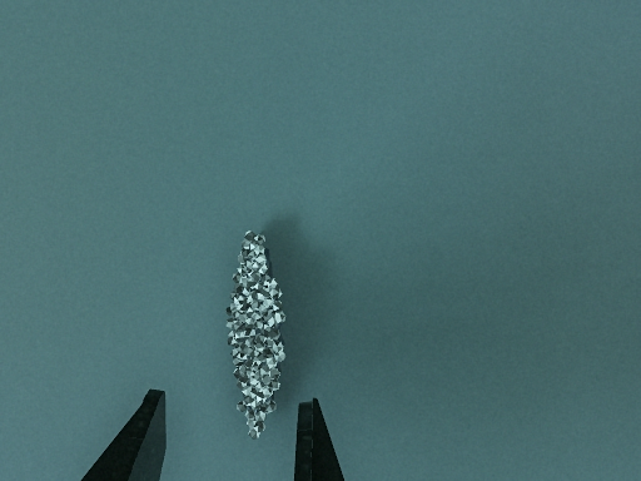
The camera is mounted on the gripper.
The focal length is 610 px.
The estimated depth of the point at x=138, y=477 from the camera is 97mm.
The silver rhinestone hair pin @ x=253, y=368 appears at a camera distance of 130mm.
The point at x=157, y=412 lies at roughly 108mm from the camera.
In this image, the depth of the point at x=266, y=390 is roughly 126mm.
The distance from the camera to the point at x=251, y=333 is 132mm.
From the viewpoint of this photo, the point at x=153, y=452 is 105mm away.
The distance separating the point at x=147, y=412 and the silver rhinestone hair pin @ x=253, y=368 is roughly 29mm.
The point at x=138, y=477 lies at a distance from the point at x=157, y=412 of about 13mm.
